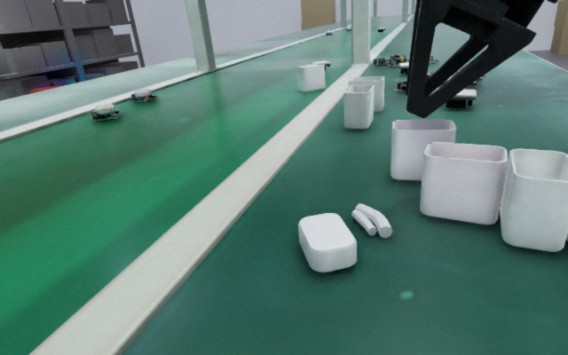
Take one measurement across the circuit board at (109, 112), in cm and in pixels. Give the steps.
Actual size ≈ 4.8 cm
Edges: (91, 112), (122, 112)
Size in the image = 122 − 91 = 31 px
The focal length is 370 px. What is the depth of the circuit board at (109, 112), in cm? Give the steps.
Distance = focal length × actual size ÷ size in the image = 370 × 4.8 ÷ 31 = 57.3 cm
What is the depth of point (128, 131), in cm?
51.0
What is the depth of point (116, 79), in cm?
106.7
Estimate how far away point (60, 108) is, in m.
0.715
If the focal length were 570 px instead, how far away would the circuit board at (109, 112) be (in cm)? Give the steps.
Distance = focal length × actual size ÷ size in the image = 570 × 4.8 ÷ 31 = 88.3 cm
